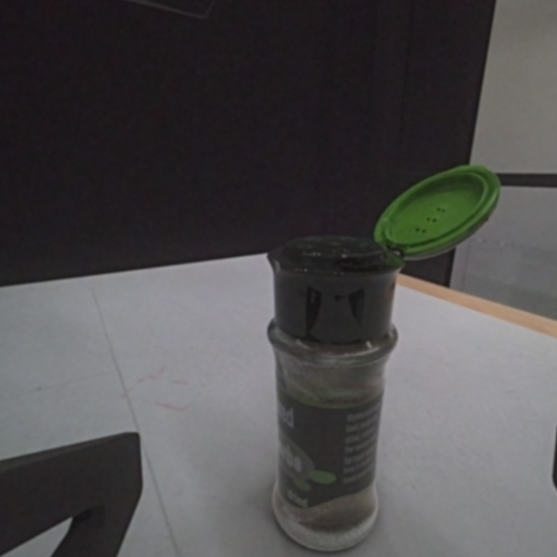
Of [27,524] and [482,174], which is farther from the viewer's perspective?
[482,174]

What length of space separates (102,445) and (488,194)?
0.375 ft

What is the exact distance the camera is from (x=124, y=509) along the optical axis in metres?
0.07

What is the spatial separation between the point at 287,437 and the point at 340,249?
63mm

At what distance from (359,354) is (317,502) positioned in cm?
5.6

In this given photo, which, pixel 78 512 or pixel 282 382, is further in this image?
pixel 282 382

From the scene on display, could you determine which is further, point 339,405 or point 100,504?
point 339,405

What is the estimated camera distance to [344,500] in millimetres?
113

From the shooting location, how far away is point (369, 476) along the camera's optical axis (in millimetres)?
116

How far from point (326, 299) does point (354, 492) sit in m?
0.07

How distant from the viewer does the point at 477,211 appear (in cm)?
10.0

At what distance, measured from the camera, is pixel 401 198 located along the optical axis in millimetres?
132

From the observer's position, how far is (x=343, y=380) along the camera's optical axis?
0.324 feet

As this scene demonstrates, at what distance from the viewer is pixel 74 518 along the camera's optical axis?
64mm

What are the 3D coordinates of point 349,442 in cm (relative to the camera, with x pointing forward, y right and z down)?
(10.6, 2.2, 5.1)

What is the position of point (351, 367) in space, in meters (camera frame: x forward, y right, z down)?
(0.096, 0.021, 0.025)

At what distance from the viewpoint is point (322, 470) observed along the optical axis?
109 millimetres
